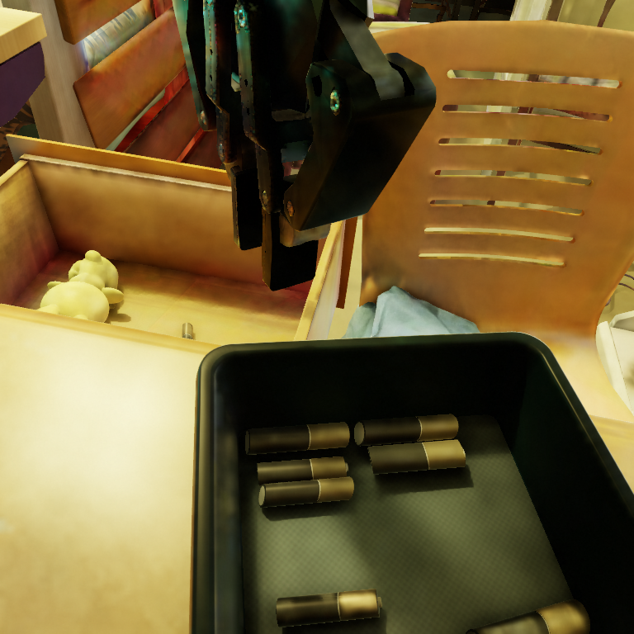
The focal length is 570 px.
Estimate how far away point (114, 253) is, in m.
0.63
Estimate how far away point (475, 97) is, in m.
0.71
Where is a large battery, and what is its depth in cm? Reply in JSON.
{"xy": [262, 446], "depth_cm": 27.1}
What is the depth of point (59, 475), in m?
0.27
